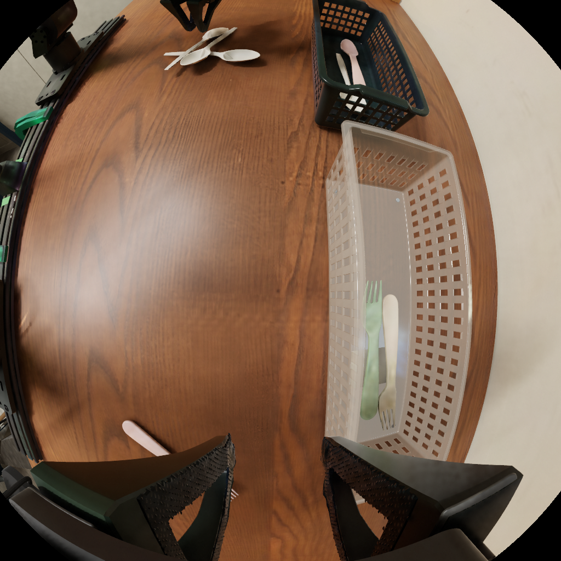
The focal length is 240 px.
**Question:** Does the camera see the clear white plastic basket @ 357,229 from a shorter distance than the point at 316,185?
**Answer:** yes

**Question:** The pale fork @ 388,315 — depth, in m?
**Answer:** I'd estimate 0.240 metres.

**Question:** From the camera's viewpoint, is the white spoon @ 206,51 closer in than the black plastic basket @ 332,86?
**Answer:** no

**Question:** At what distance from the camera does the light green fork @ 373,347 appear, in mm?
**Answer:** 233 millimetres or so.

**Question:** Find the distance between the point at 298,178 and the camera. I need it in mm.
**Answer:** Close to 250 millimetres.

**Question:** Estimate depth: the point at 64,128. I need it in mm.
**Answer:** Estimated at 215 millimetres.

